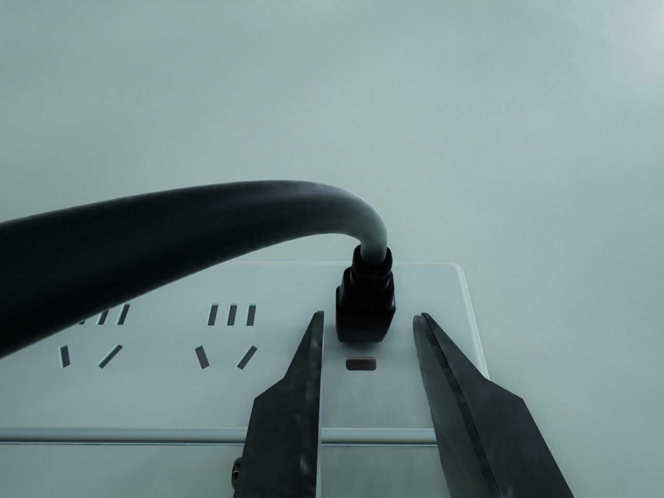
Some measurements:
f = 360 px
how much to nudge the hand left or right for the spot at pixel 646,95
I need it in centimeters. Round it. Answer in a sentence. The left-right offset of the spot at pixel 646,95 with respect to the end effector is 16cm right.
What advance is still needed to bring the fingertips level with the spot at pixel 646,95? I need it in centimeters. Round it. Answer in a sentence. Only counting the approach direction, the spot at pixel 646,95 is forward of the fingertip plane by 14cm.
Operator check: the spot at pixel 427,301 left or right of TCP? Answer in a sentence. With respect to the fingers, the spot at pixel 427,301 is located on the right.
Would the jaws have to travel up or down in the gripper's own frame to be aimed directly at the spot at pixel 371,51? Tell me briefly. Shift up.
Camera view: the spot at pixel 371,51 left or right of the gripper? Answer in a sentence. In this image, the spot at pixel 371,51 sits on the gripper's right.
